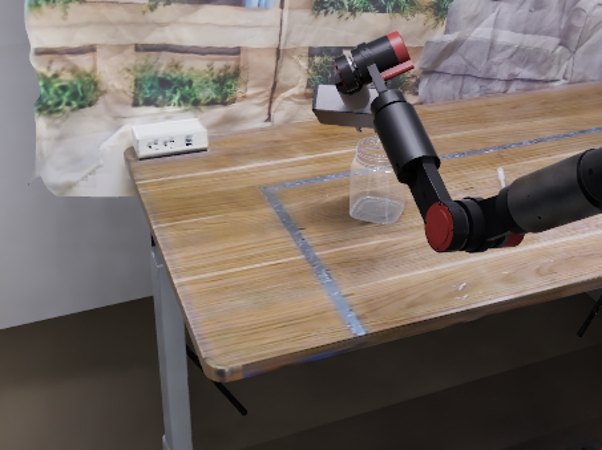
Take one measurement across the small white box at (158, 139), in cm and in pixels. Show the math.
Actual size ~ 14.4 cm
Opposite edges: (132, 143), (207, 133)
Apparent size = sqrt((207 - 132)**2 + (143 - 133)**2) = 76 px
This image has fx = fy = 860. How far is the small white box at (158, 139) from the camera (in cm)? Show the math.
Distance from the camera = focal length * actual size / apparent size = 860 * 14.4 / 76 = 162.9 cm
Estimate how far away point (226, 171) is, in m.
1.650
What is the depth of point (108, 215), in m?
2.583
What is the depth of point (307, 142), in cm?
178.4
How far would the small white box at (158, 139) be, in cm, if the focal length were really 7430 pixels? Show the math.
Distance from the camera = focal length * actual size / apparent size = 7430 * 14.4 / 76 = 1407.8 cm
